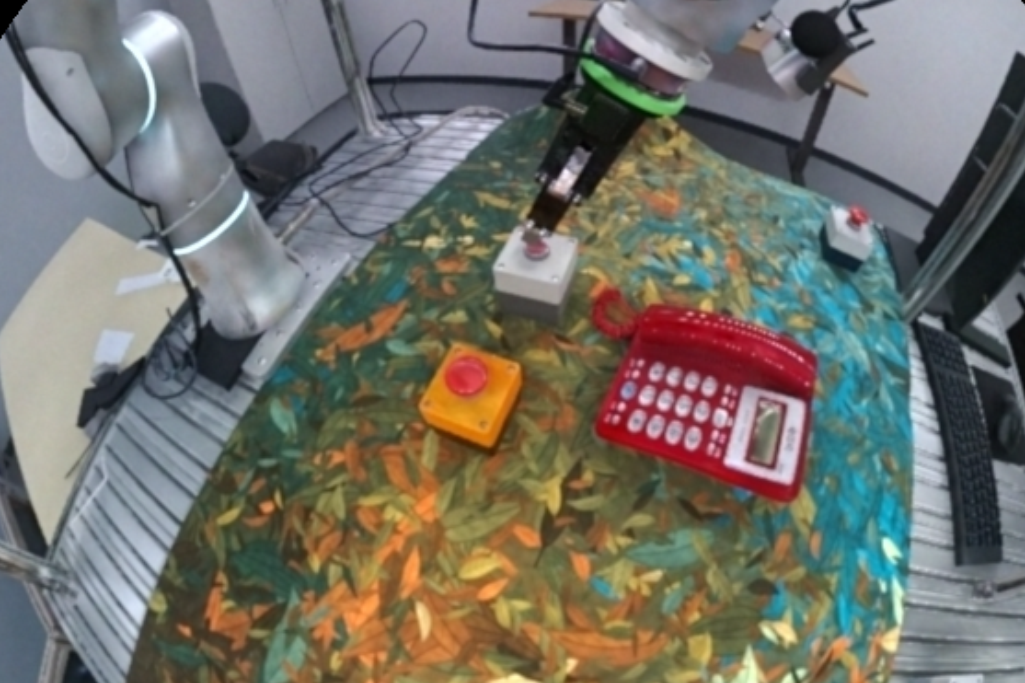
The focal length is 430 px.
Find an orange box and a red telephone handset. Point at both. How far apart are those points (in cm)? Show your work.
Orange box: at (462, 400), depth ~ 38.4 cm
Red telephone handset: at (773, 347), depth ~ 37.1 cm
Gap across the image ~ 30.3 cm
Depth gap = 38.4 - 37.1 = 1.3 cm
Total distance = sqrt(gap across the image**2 + depth gap**2) = sqrt(30.3**2 + 1.3**2) = 30.3 cm
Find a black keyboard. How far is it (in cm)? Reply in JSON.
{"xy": [978, 538], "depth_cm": 29.5}
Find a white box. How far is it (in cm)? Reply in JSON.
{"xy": [529, 286], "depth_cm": 45.3}
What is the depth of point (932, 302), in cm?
49.5
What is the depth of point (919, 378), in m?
0.44
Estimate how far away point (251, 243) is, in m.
0.44
